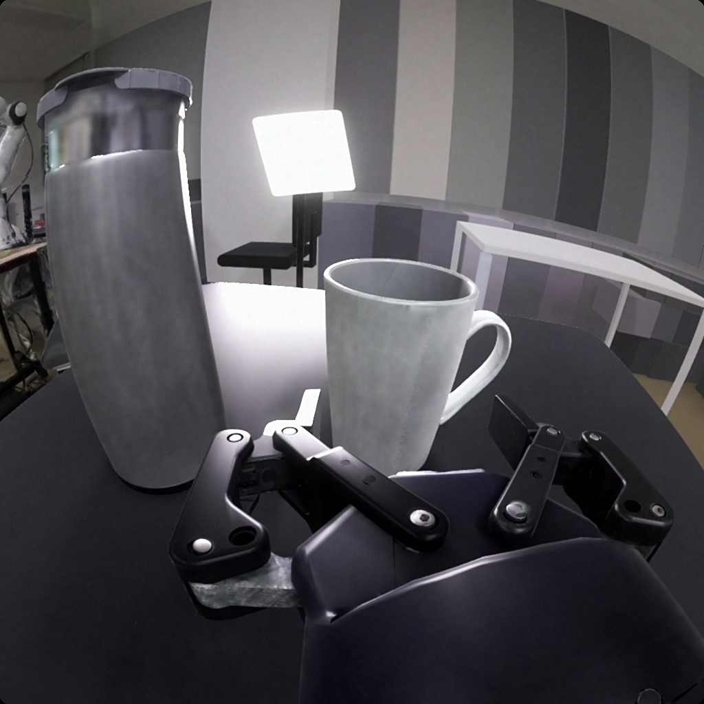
Q: how far apart the white mug at <411, 360> and the silver flask at <172, 401>
A: 4 cm
B: 13 cm
C: 7 cm
D: 23 cm
A: B: 13 cm
Q: how far apart point <80, 608> and the grey flask lid at <170, 84>
A: 12 cm
B: 57 cm
C: 124 cm
D: 26 cm
A: D: 26 cm
Q: how far apart point <619, 371> and point <313, 463>
A: 177 cm
B: 352 cm
C: 89 cm
D: 45 cm
A: D: 45 cm
Q: how far apart point <161, 106> and point <269, 656>
A: 92 cm
B: 49 cm
C: 26 cm
A: C: 26 cm
Q: how far apart point <550, 496> and point <177, 586>
A: 24 cm
B: 15 cm
A: A: 24 cm
